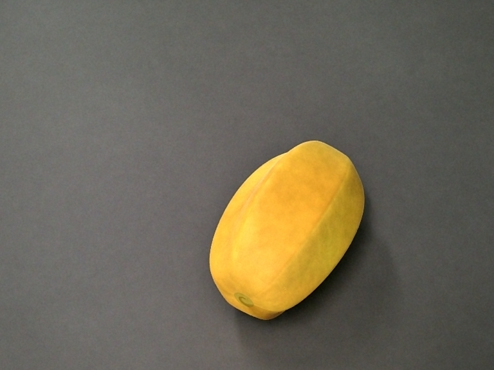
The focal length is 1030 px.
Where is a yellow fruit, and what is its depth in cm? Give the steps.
Location: (261, 254)
Endpoints: (230, 303), (342, 153)
Size in the image = √((342 - 230)² + (303 - 153)²) = 187 px
Physical size ≈ 7.9 cm
Depth = focal length · physical size / size in the image = 1030 · 7.9 / 187 = 43.5 cm
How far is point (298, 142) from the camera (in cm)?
50.1
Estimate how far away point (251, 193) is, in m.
0.426
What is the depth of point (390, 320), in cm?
43.1
